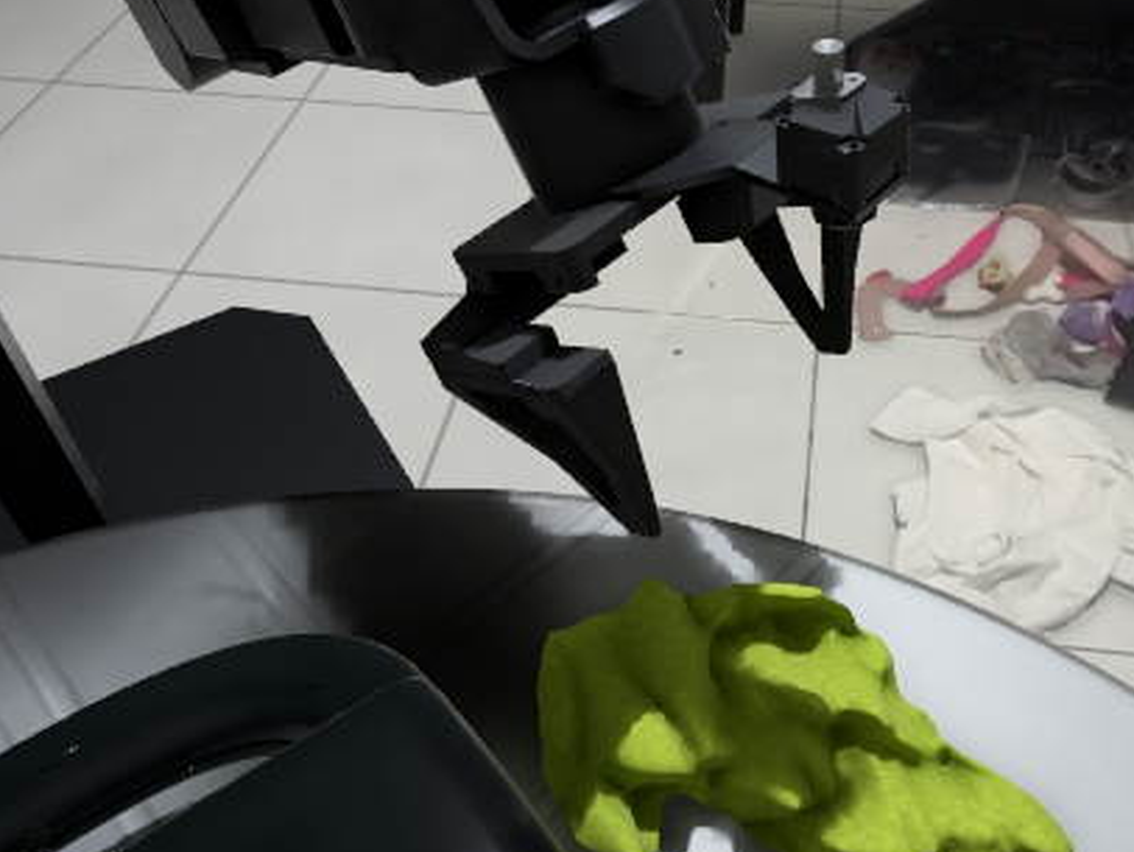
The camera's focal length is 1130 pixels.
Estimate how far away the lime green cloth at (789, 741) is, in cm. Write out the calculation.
True size ≈ 16.7 cm
Edges: (536, 687), (1030, 794)
Size in pixels = √((1030 - 536)² + (794 - 687)²) = 505 px
Depth = focal length × true size / size in pixels = 1130 × 16.7 / 505 = 37.4 cm
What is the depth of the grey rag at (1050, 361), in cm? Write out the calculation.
True size ≈ 15.0 cm
Edges: (1000, 328), (1097, 393)
Size in pixels = √((1097 - 1000)² + (393 - 328)²) = 117 px
Depth = focal length × true size / size in pixels = 1130 × 15.0 / 117 = 144.9 cm
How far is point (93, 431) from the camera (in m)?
1.102
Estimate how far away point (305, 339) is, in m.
1.201
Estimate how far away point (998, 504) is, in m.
1.317
